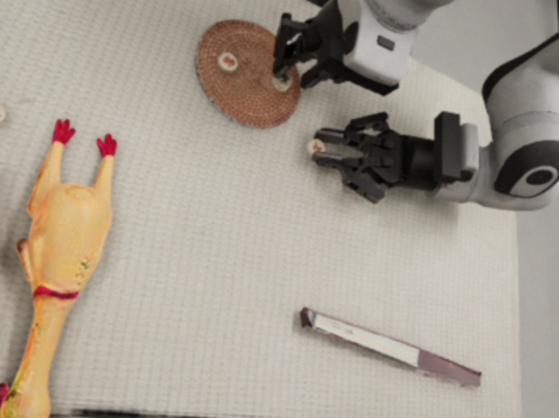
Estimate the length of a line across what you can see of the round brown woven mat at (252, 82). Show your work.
True size: about 15.8 cm
Endpoints: (211, 25), (282, 123)
Size in the image = sqrt((282 - 211)^2 + (123 - 25)^2) = 121 px
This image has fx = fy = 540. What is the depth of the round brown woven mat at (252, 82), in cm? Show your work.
Depth = focal length * true size / size in the image = 540 * 15.8 / 121 = 70.5 cm
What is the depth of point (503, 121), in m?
0.694
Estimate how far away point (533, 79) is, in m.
0.697
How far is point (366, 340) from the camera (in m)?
0.701
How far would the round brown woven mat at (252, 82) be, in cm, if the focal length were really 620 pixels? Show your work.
Depth = focal length * true size / size in the image = 620 * 15.8 / 121 = 81.0 cm
